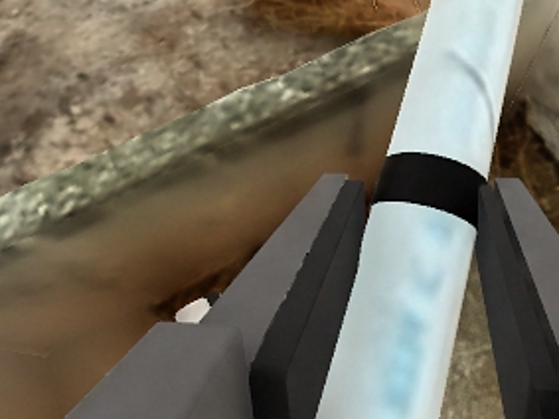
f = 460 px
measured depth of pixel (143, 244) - 0.138 meters
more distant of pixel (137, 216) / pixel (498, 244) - pixel (137, 216)
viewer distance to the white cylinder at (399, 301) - 0.066 meters
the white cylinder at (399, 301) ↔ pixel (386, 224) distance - 0.012 meters
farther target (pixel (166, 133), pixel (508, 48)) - pixel (166, 133)
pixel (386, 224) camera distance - 0.071 meters
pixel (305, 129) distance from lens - 0.120 meters
